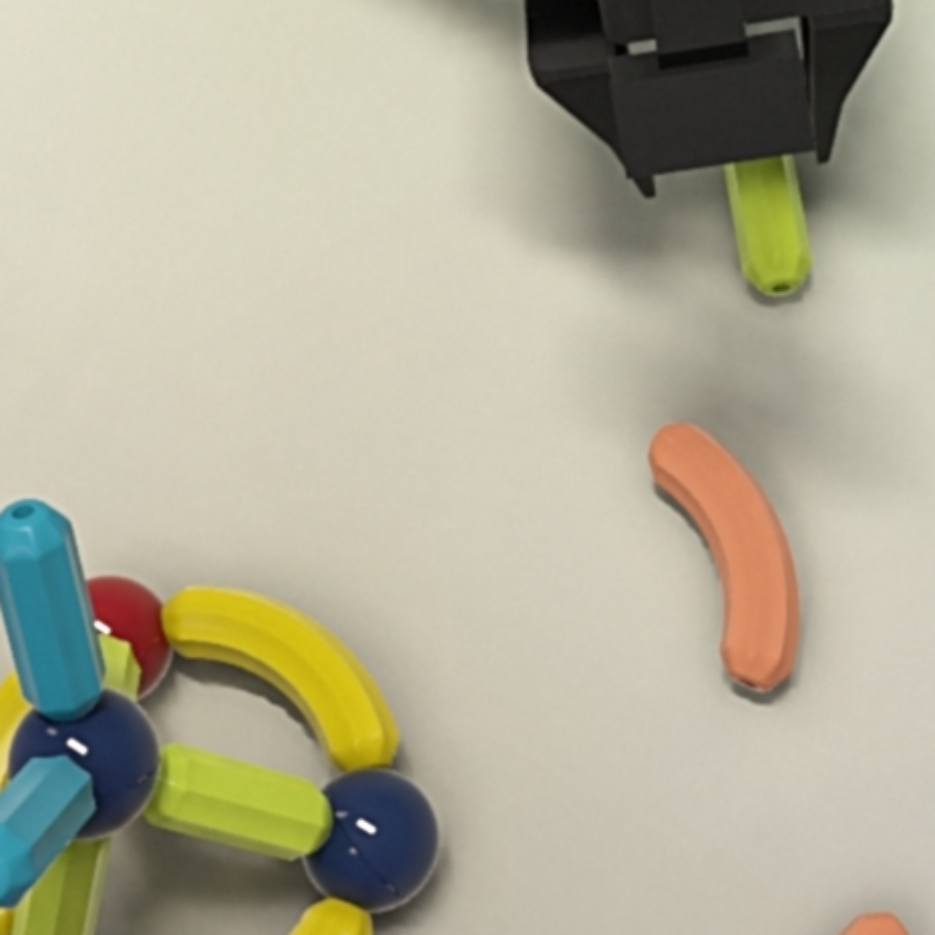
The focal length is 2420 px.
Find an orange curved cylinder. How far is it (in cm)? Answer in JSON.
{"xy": [749, 537], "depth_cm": 62.9}
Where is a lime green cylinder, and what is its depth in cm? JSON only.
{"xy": [775, 210], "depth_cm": 67.2}
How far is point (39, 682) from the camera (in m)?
0.539
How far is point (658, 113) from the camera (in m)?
0.531
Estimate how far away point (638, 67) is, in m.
0.540
